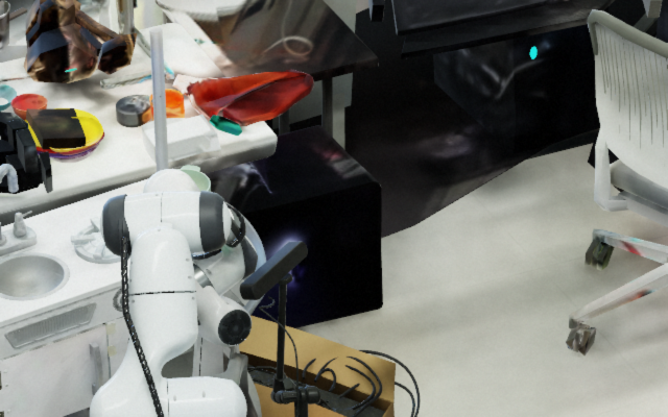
Depth estimate for the tap knob @ (x=21, y=225), please.
5.04 meters
I need to know which is nearer the camera, the spot at (x=591, y=269) or the spot at (x=134, y=251).
the spot at (x=134, y=251)
Assess if the spot at (x=505, y=368) is at a larger distance from the camera than the spot at (x=114, y=364).
yes
